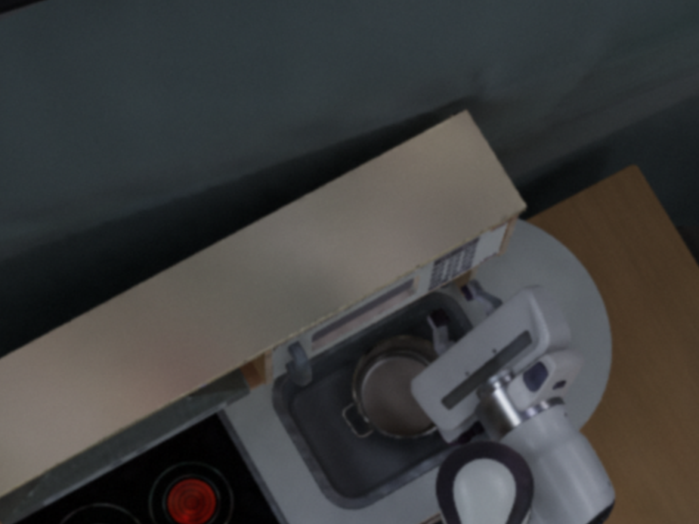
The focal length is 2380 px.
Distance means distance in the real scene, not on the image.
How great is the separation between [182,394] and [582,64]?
53.7 cm

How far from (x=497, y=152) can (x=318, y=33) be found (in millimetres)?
833

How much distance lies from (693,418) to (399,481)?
26.18 inches

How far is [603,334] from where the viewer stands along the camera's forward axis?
274.1 cm

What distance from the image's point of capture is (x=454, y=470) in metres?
2.437

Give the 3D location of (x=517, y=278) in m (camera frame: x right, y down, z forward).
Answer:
(0.195, 0.019, 2.757)

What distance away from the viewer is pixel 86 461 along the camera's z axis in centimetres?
237.4

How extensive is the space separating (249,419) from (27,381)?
460mm

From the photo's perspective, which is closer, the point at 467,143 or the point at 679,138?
the point at 467,143

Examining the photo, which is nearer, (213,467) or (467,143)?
(467,143)

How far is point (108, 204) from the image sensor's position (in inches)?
90.98

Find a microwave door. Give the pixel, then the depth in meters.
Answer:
(294, 356), 2.334 meters

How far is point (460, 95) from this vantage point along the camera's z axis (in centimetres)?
237.3

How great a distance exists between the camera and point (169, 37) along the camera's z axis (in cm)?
197.6

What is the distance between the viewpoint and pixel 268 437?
8.840ft

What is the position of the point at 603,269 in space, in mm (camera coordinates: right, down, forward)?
(348, 10, 3258)

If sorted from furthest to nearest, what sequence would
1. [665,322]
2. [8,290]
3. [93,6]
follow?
[665,322] → [8,290] → [93,6]

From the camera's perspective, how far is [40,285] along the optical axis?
8.212 feet
